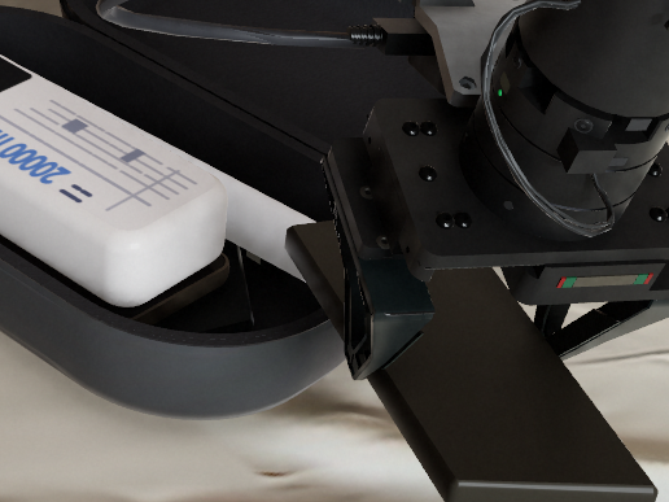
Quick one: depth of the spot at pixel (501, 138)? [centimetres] The camera is separated from the spot at pixel (501, 138) by 48.5 cm.
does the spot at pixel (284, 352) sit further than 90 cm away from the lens nope
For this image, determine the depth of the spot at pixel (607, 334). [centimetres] The distance between the lens and the spot at pixel (607, 334) is 60.2 cm.
